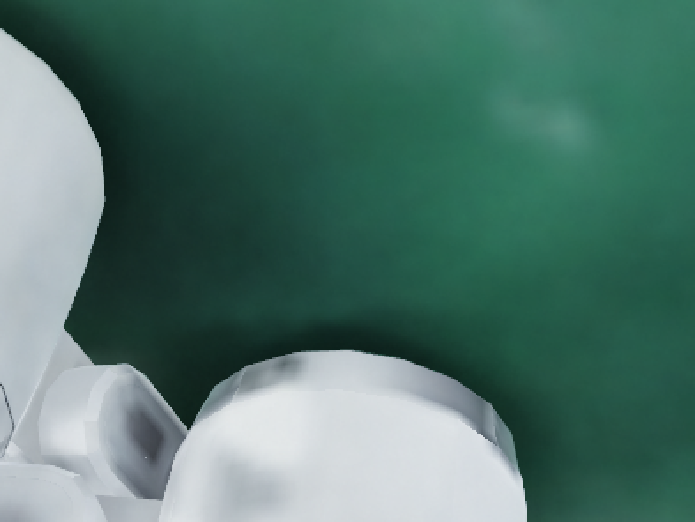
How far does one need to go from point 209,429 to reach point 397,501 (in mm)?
34

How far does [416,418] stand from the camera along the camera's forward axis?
0.141 m

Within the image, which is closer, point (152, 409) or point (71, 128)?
point (71, 128)

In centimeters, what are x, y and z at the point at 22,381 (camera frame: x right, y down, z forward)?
(-4.2, 1.6, 12.6)

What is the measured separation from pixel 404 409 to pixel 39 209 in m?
0.059

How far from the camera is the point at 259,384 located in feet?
0.490

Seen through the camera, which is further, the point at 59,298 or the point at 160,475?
the point at 160,475

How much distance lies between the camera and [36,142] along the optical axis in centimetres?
13.1

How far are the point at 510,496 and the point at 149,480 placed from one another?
6.1 centimetres

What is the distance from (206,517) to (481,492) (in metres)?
0.040

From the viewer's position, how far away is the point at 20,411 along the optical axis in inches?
5.03

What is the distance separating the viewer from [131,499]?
15.6 cm

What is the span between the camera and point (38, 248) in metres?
0.127

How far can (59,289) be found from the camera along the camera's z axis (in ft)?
0.437

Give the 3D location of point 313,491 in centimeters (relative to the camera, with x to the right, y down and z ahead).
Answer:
(-0.5, 3.2, 13.2)

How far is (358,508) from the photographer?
13.0 cm

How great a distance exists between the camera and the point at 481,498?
0.140 meters

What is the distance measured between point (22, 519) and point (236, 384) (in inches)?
1.45

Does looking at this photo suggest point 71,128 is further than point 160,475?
No

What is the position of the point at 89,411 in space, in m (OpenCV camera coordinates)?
(-0.041, 0.024, 0.152)
